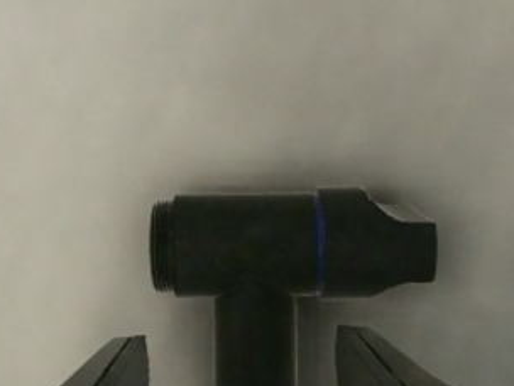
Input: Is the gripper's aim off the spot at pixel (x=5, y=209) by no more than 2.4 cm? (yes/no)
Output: No
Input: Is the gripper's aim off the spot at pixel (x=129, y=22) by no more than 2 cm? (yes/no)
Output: No
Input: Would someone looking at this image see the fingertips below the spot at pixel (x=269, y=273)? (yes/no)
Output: Yes
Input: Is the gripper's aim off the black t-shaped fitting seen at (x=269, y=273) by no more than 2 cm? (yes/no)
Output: Yes
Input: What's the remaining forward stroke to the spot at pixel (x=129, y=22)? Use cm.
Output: 6.6
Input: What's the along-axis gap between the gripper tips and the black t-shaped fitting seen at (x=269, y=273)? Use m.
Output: 0.012
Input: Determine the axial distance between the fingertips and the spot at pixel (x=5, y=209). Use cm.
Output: 3.8
